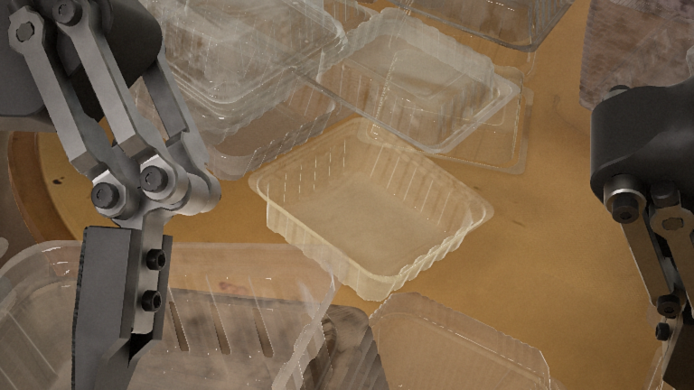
Determine whether point (17, 240) or point (150, 342) is closer to the camera. Reply in plain English.
Answer:
That would be point (150, 342).
How far is the clear plastic container at pixel (355, 208) from where the picture was taken? Reply in plain English.
Answer:
About 29.9 inches.
Depth to point (642, 263), please. Reply in plain English.
Answer:
13.3 inches from the camera.
How far away does point (693, 269) sit from the point where this was shot? Reply in plain English.
Answer:
It's 13.3 inches away.
Estimate how far the clear plastic container at pixel (355, 208) lies from point (664, 366) in the physical scene. Reply in plain English.
Answer:
Looks like 15.3 inches.
From point (150, 342), how far is point (150, 181)? Reply in plain English.
Answer:
Roughly 1.7 inches.
